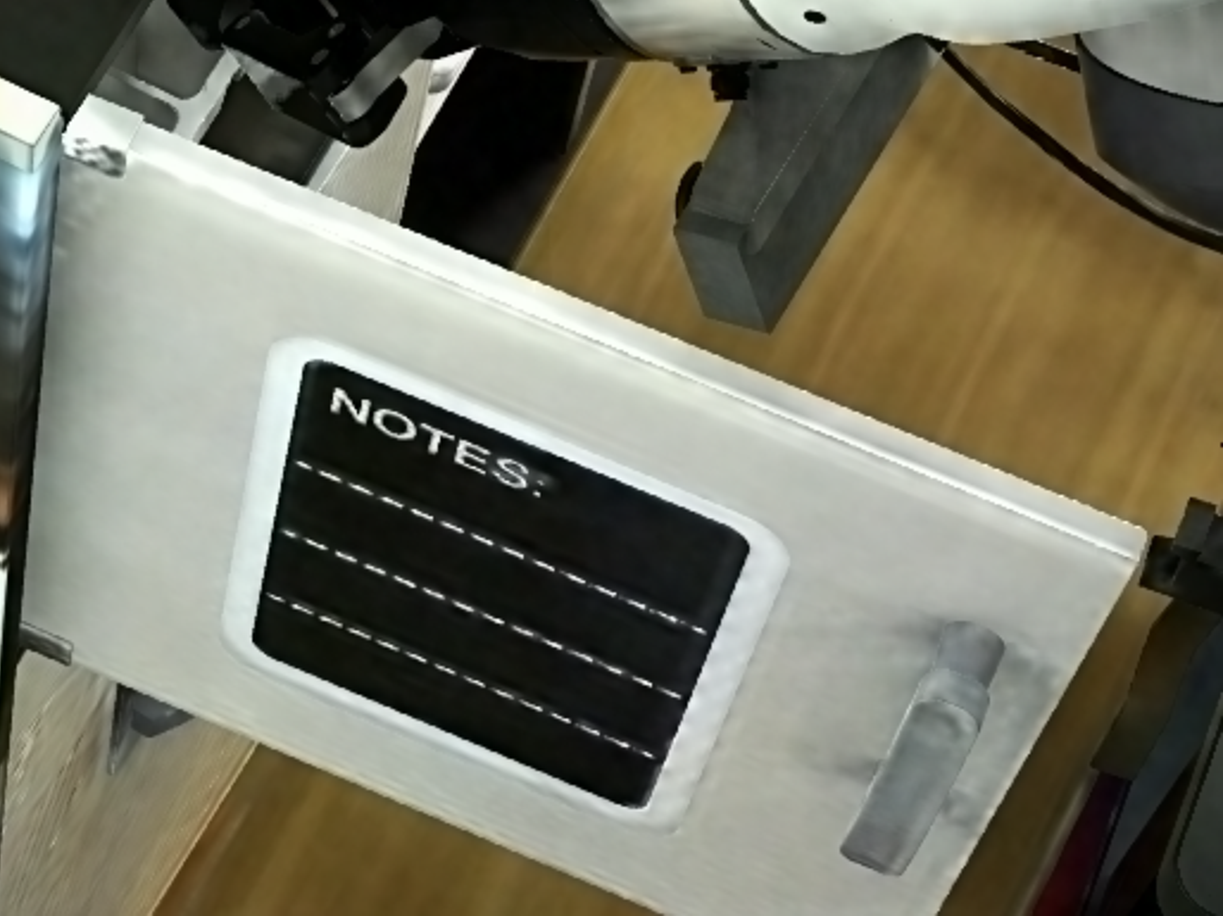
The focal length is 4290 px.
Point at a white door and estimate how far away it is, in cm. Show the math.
Location: (427, 477)
Edges: (43, 366), (1020, 770)
Span in pixels = sqrt((1020 - 43)^2 + (770 - 366)^2) = 1057 px
Real span ≈ 26.5 cm
Depth = focal length * real span / span in pixels = 4290 * 26.5 / 1057 = 107.6 cm
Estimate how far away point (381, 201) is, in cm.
145.0
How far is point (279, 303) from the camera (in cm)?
102.4
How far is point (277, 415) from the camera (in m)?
1.067
